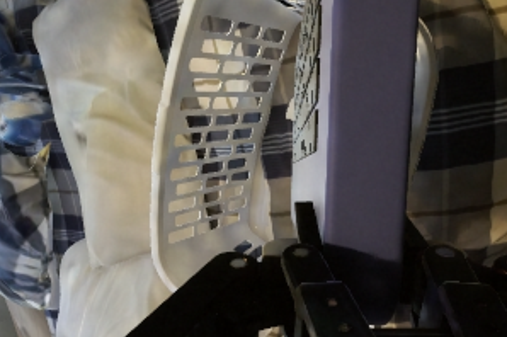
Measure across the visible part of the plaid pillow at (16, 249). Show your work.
Real size ≈ 57.0 cm
Edges: (9, 151), (20, 304)
Apparent size = sqrt((20 - 9)^2 + (304 - 151)^2) = 153 px
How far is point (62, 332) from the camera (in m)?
1.38
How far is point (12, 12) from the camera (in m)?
1.30
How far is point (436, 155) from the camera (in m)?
0.72
